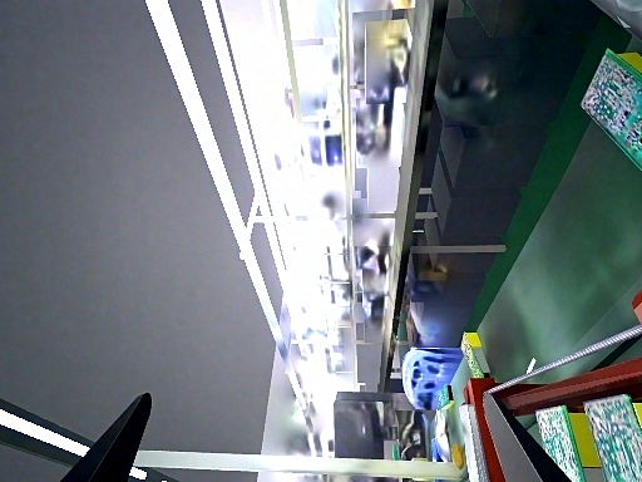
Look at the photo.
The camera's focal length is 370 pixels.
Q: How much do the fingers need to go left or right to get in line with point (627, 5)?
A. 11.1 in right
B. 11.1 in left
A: A
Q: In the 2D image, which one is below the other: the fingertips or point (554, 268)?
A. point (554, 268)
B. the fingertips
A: B
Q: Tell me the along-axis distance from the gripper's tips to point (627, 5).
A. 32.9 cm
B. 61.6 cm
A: A
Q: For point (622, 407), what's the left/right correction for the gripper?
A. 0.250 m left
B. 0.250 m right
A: B
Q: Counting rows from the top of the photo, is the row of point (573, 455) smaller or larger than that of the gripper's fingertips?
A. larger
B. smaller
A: A
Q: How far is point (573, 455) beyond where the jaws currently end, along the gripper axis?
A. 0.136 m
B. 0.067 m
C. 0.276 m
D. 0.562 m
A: A
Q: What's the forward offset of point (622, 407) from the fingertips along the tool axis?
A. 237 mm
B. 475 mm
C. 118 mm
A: C
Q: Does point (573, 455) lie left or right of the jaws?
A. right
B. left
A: A
